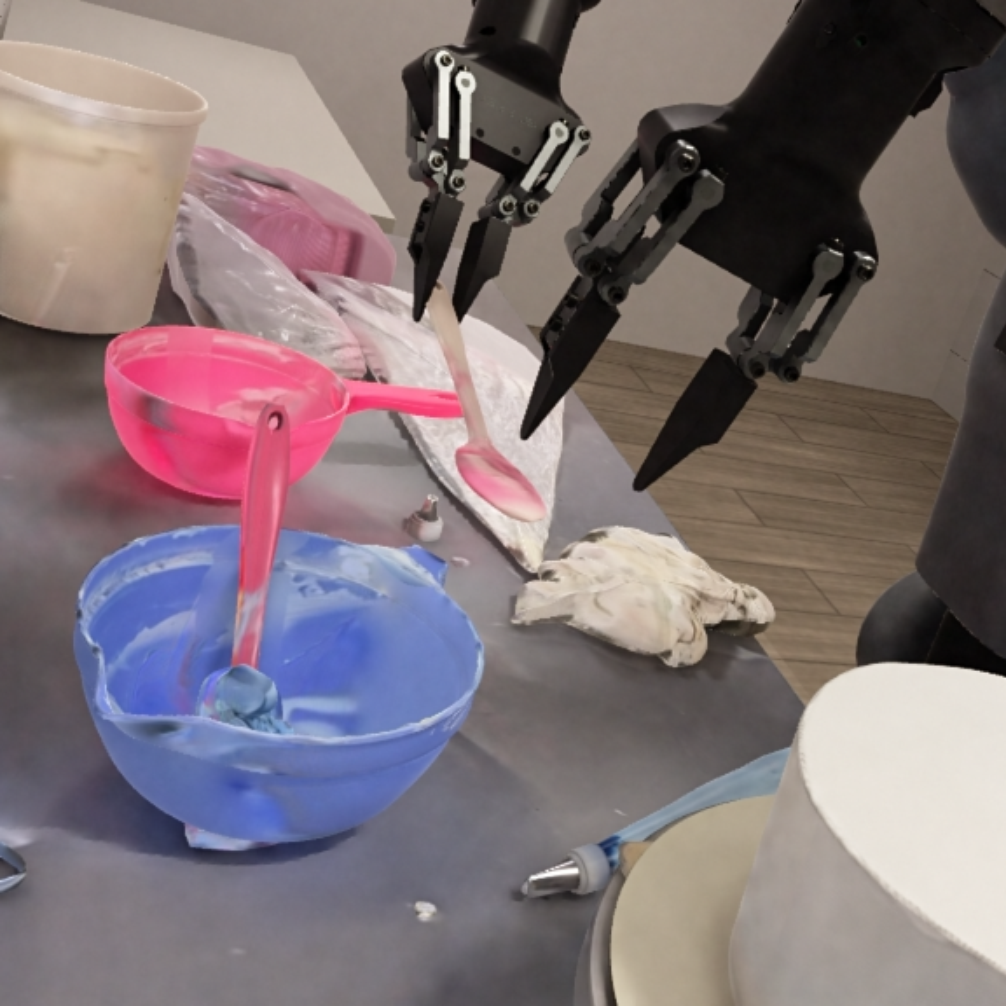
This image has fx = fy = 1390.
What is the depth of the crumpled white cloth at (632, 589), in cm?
104.5
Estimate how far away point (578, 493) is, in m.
1.20
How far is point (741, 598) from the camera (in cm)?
103.1
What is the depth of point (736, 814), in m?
0.61
